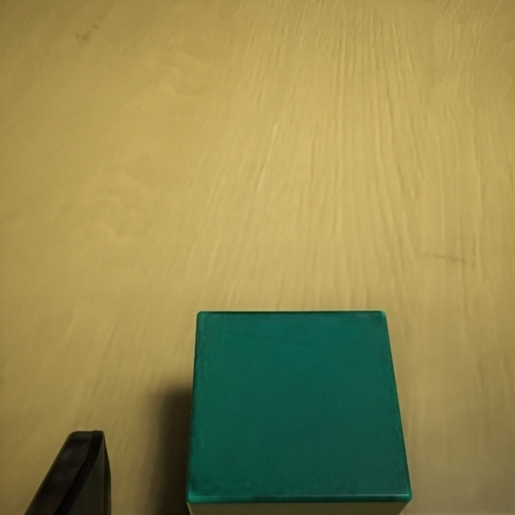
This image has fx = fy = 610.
[INFO] the spot at column 82, row 298 forward offset from the fingertips along the gripper's pointing direction: 9 cm
[INFO] jaw alignment to the spot at column 82, row 298: Left: 8 cm, up: 0 cm
[INFO] fingertip plane to the spot at column 269, row 83: 19 cm
